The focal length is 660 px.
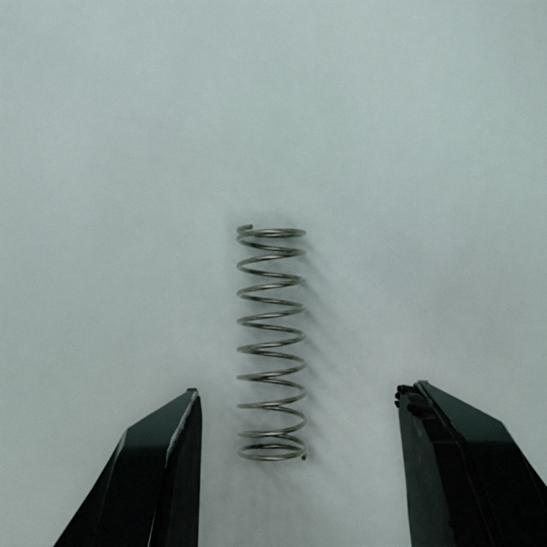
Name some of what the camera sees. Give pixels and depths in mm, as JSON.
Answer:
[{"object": "metal coil spring", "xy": [301, 279], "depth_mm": 141}]

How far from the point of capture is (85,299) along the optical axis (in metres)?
0.152

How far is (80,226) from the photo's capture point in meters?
0.153

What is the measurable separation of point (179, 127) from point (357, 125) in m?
0.042

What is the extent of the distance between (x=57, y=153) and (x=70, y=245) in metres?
0.022

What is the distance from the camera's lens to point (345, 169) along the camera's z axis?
15.5 centimetres

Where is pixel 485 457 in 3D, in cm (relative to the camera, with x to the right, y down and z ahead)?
(2.7, 2.3, 8.3)

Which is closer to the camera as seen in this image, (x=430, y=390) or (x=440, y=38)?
(x=430, y=390)

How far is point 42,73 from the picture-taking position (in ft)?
0.508

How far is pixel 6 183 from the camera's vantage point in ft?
0.503

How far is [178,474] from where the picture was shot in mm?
86

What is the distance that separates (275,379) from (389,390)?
27 mm

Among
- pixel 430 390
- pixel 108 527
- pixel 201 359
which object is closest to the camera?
pixel 108 527

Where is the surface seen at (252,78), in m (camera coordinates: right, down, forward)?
(-0.005, -0.046, 0.155)

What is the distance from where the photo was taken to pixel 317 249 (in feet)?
0.504

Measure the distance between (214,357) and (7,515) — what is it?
5.9 centimetres

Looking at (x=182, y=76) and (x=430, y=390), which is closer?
(x=430, y=390)

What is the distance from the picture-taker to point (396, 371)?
0.153 m
